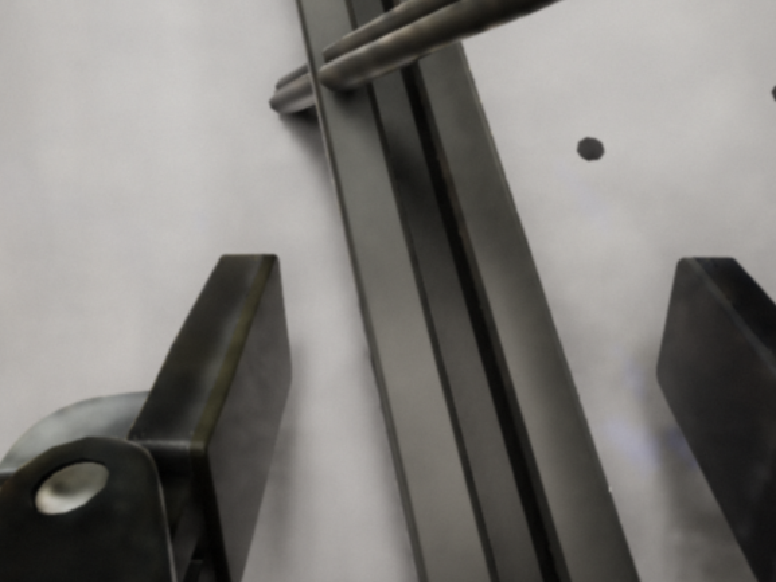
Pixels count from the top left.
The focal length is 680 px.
Q1. Determine if the end effector, advanced 6 cm along its pointing direction, would still be short of pixel column 607, row 215. (yes/no)
A1. no

Q2. how do i move the hand so it points straight at pixel column 530, row 35, left/right and up/down
Measure in cm.
A2. right: 1.5, up: 2.8

Q3. What forward distance along the tool axis separates the fingertips from pixel column 75, row 266 in cm?
A3. 2.0

Q4. 4 cm forward along the gripper axis — would that still leave it short of pixel column 530, row 35? (yes/no)
A4. yes

Q5. Estimate the sideways and vertical offset of pixel column 607, row 215 from the gripper's line of sight. Measure in cm.
A5. right: 2.6, up: 0.2

Q6. Must the end effector translate rightward to align with pixel column 75, row 266? (yes/no)
A6. no

